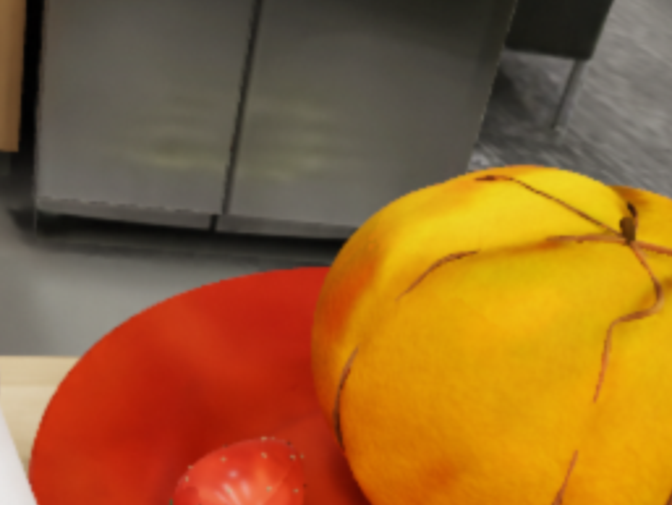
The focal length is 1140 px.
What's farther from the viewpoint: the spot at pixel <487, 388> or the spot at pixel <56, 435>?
The spot at pixel <56, 435>.
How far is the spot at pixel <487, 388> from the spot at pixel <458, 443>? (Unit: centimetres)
Around 1.6 centimetres.
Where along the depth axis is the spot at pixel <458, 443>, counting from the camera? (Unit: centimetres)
Around 27.8 centimetres.
